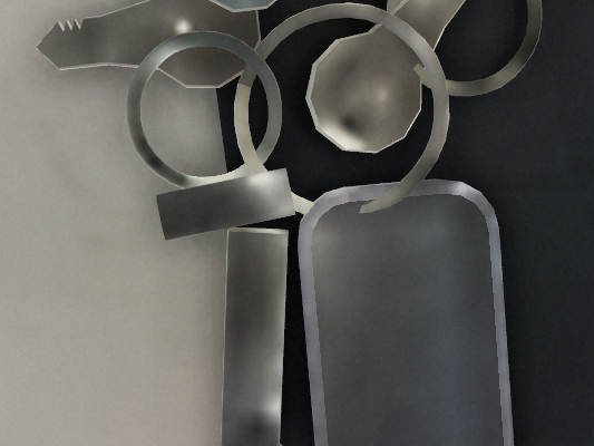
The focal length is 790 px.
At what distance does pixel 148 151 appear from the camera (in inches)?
4.54

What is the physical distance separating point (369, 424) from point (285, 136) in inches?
1.81

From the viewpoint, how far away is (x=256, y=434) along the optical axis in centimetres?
12.0

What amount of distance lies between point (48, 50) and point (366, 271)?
0.190 ft

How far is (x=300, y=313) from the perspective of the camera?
0.13 meters

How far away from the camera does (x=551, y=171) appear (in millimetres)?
126

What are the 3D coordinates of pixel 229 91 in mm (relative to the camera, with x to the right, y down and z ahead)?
(-11, -21, 125)

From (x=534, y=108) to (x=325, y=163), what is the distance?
3.4 cm

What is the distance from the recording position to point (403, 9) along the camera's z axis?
0.383 feet

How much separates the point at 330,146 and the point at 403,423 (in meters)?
0.04

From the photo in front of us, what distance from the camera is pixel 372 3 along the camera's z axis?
0.12 m

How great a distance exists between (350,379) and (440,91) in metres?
0.04

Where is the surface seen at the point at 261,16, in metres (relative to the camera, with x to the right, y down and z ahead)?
(-0.006, -0.032, 0.125)

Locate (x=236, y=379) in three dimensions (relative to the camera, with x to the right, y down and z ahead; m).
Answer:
(-0.009, 0.024, 0.119)

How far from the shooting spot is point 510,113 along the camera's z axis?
126 mm

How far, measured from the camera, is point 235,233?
0.12 metres

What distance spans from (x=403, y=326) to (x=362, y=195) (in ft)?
0.07

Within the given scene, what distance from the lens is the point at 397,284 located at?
0.12m
